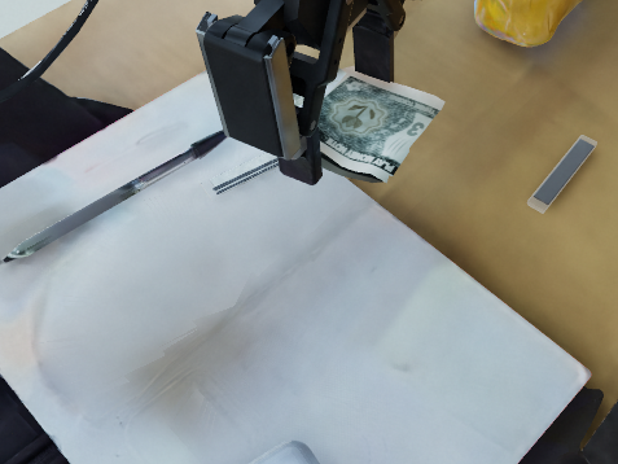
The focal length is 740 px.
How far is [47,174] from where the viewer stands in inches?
17.07

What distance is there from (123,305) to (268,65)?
0.549 feet

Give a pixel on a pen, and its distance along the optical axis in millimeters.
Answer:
(31, 246), 398 millimeters

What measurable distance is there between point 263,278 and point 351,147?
0.083 metres

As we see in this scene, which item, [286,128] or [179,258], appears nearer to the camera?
[286,128]

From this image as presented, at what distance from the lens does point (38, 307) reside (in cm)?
38.2

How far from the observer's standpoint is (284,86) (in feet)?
0.928

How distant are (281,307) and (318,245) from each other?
0.139ft

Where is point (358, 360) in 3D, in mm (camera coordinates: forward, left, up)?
(360, -25, -62)

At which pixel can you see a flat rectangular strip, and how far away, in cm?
(249, 173), 42.6 cm

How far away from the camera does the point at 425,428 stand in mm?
339

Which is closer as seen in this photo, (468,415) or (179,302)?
(468,415)

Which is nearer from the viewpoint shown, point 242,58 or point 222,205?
point 242,58

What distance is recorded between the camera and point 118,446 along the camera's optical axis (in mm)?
339

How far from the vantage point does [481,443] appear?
0.334 metres

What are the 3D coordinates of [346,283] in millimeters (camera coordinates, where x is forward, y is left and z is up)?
(385, -20, -26)

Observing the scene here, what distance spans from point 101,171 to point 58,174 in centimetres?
2.4

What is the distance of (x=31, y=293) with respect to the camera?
387 millimetres

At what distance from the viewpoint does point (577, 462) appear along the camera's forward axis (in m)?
0.314
